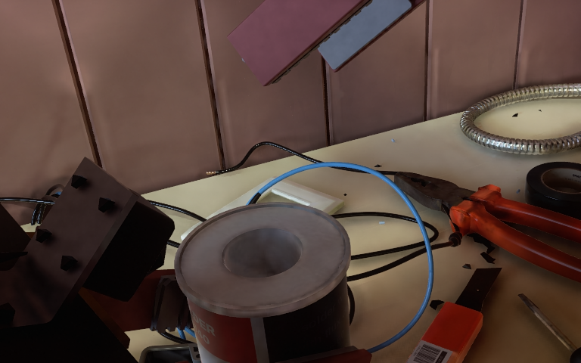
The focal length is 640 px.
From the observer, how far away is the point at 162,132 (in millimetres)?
589

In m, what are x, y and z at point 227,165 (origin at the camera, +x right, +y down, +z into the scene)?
(-0.062, -0.016, 0.630)

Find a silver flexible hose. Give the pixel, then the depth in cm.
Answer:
[506,144], 60.7 cm

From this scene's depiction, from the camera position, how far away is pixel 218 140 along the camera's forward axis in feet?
2.021

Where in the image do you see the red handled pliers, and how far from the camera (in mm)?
(481, 212), 500 mm

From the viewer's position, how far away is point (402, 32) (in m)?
0.634

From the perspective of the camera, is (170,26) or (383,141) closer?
(170,26)

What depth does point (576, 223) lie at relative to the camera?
0.478 metres

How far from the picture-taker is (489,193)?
20.47 inches

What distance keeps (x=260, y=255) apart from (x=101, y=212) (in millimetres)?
76

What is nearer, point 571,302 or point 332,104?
point 571,302

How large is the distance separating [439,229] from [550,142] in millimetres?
166

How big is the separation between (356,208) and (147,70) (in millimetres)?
218

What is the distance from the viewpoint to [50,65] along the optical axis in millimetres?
528

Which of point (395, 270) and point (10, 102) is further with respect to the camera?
point (10, 102)

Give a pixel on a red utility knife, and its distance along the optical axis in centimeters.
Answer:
(450,342), 39.0 centimeters

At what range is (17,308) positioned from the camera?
5.79 inches

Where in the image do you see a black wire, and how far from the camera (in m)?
[415, 221], 0.528 m

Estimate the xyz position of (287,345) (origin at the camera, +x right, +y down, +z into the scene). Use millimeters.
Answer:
(-1, 48, 187)

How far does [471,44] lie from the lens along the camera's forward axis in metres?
0.670

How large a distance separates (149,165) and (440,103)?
315 mm
